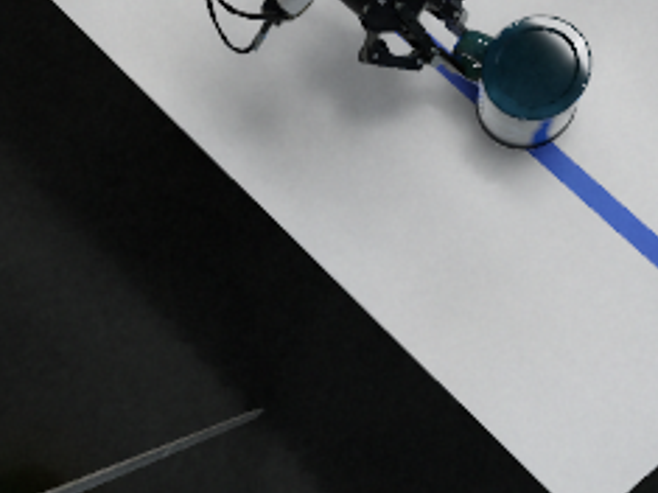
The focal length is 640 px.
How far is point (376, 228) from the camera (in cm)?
70.5
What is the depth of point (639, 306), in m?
0.648
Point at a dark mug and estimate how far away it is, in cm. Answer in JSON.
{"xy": [516, 93], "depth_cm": 58.8}
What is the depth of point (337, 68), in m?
0.716
